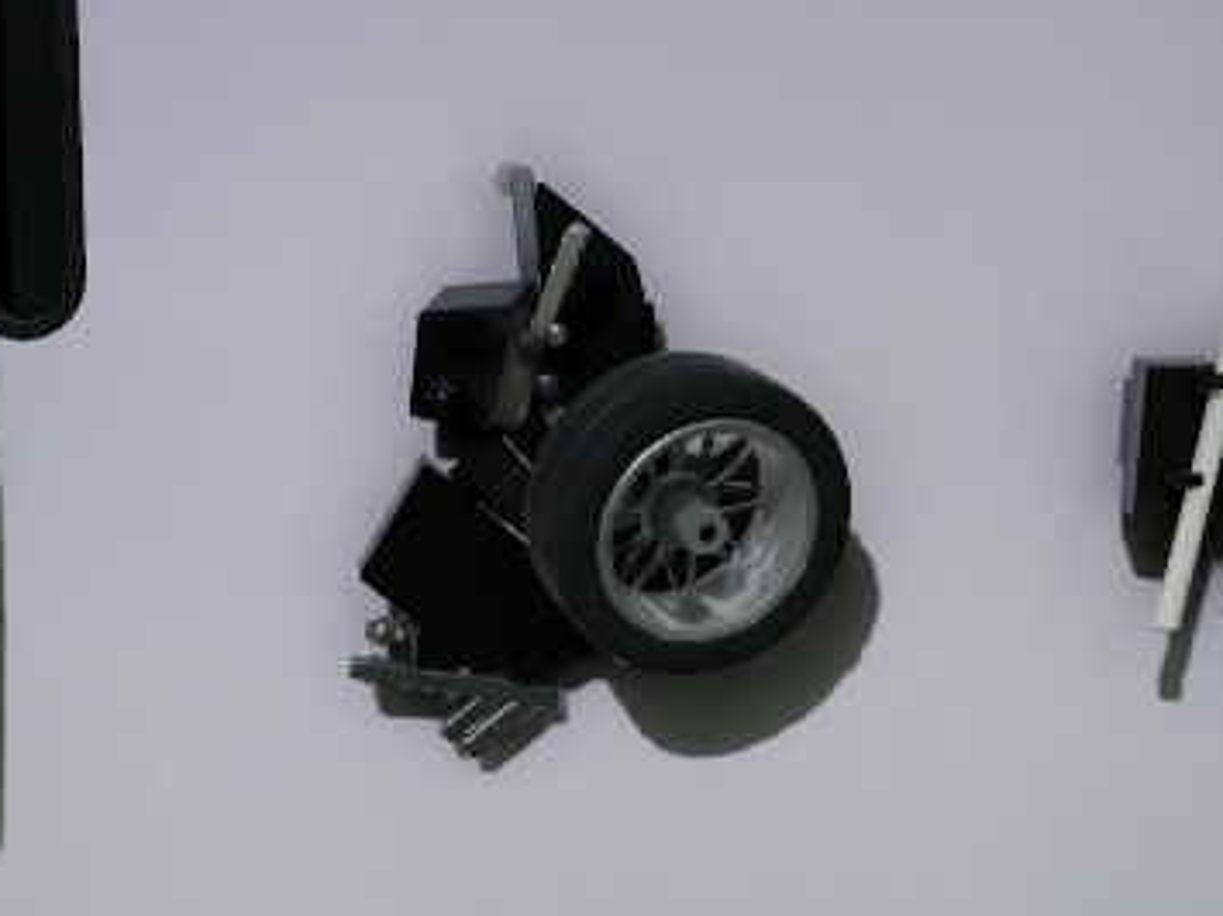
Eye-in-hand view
Question: How wide must the gripper open to fit around the loose wheel at (794, 528), in cm? Return JSON.
Answer: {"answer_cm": 4.8}

Question: Camera-to-loose wheel at (794, 528) range, in cm? Return JSON.
Answer: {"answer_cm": 23.4}

